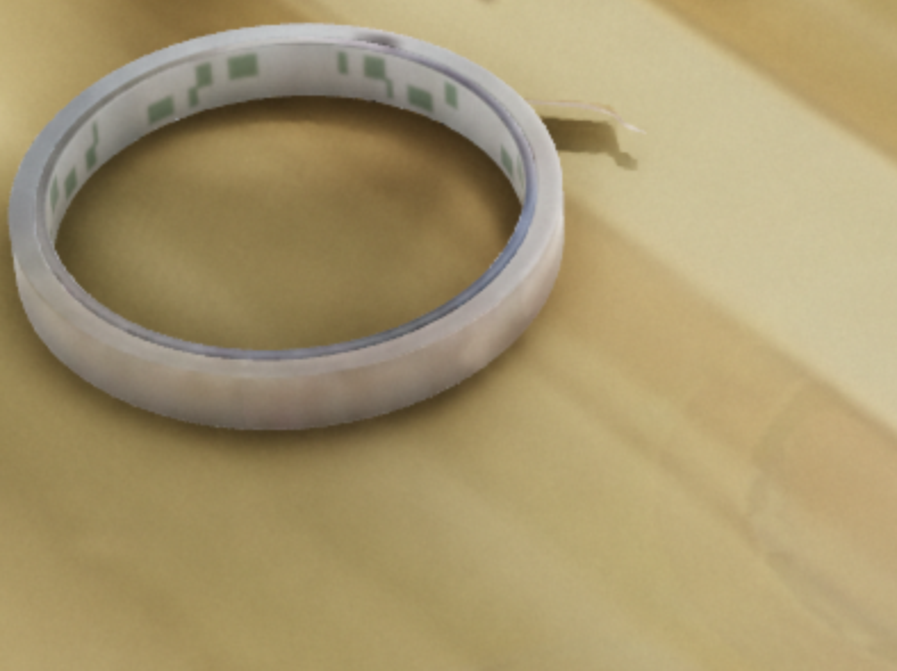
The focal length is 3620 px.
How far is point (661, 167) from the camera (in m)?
0.62
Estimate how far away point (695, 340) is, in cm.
58.6
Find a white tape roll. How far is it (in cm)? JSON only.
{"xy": [174, 83], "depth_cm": 62.5}
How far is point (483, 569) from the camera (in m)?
0.55
